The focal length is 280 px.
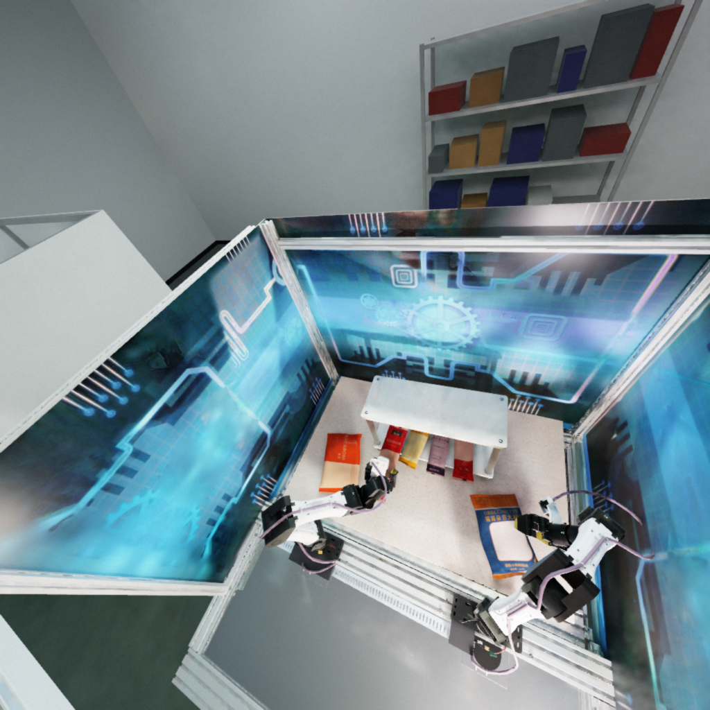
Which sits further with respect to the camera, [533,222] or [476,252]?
[476,252]

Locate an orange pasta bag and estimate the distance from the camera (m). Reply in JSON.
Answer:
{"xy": [337, 475], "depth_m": 1.246}

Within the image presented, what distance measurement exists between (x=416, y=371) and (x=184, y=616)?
6.670ft

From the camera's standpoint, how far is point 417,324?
1127 millimetres

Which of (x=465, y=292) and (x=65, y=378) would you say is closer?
(x=465, y=292)

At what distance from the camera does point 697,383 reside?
2.136 feet

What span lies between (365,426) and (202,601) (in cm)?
155.4

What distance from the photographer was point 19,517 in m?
0.55

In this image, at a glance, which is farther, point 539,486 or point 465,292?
point 539,486

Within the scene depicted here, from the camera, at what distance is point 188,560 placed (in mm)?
935

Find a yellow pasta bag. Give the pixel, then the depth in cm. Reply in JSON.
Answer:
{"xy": [414, 453], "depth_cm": 118.7}

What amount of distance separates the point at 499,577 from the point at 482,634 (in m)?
0.17

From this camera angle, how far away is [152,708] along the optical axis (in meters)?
1.46

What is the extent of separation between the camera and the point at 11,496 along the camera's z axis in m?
0.53

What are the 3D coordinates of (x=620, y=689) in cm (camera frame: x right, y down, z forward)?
(69.9, 87.9, 73.2)

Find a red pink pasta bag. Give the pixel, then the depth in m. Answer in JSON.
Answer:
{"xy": [466, 469], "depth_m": 1.105}

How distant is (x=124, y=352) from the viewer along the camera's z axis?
664 mm

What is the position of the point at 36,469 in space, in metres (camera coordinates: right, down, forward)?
(-0.638, 0.228, 0.557)

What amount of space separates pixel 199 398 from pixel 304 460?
66.9cm

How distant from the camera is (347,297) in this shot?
115.9 centimetres
